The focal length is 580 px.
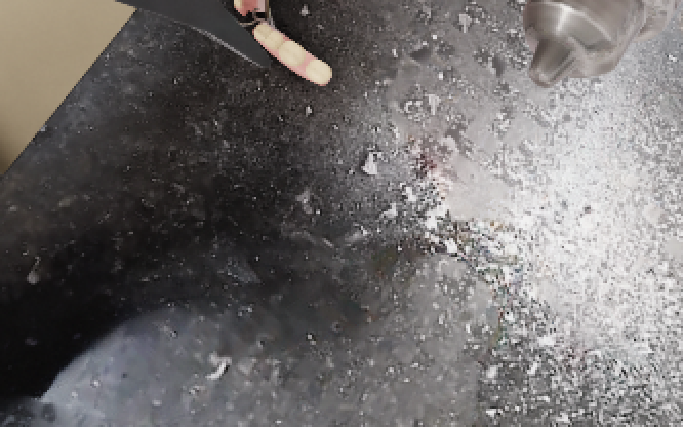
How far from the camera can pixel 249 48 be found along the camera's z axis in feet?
0.631

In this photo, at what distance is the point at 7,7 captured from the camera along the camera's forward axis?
111.6cm

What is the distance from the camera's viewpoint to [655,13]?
0.435ft

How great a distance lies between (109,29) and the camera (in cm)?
112.1

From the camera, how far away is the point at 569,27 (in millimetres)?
131

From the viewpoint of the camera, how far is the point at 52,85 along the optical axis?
111.6cm

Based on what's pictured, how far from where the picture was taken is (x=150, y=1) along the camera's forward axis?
152mm

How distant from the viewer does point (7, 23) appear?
1.115 metres

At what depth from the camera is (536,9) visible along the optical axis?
0.451 ft
